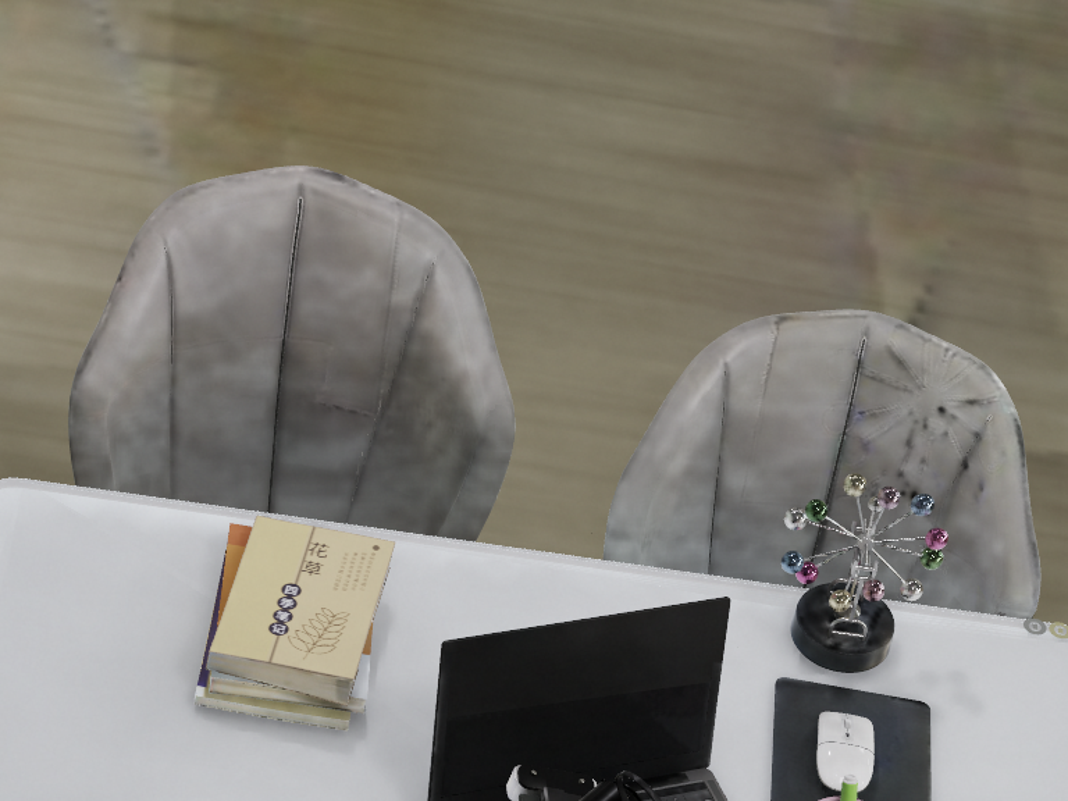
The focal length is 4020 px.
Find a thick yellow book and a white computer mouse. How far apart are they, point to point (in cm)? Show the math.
Thick yellow book: at (312, 591), depth ~ 391.2 cm
White computer mouse: at (850, 753), depth ~ 390.2 cm
Gap in the image plane ~ 54.6 cm
Depth gap = 391.2 - 390.2 = 1.0 cm
Distance = sqrt(gap in the image plane**2 + depth gap**2) = sqrt(54.6**2 + 1.0**2) = 54.6 cm
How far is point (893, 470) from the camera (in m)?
4.265
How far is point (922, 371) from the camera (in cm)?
423.5
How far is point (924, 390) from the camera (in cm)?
424.0
